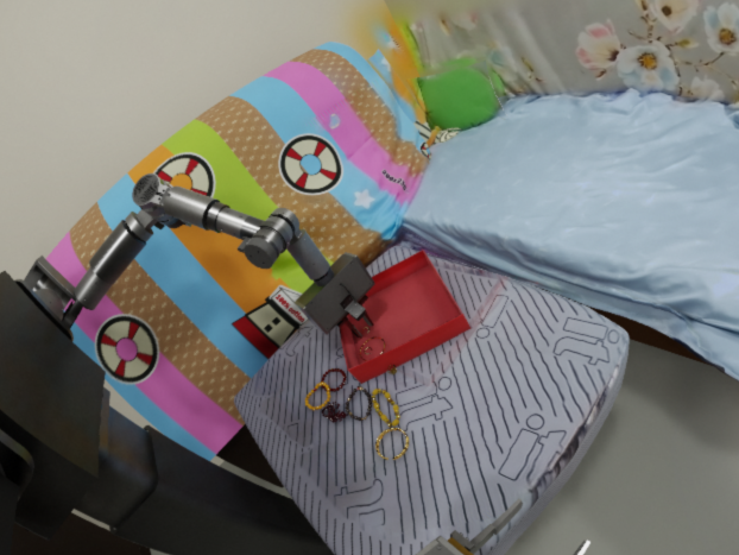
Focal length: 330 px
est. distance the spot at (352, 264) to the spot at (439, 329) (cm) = 21
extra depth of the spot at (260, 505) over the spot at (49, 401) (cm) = 27
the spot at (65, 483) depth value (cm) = 21
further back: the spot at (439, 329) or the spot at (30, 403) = spot at (439, 329)
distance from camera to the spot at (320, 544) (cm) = 56
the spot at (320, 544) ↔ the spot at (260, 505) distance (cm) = 18
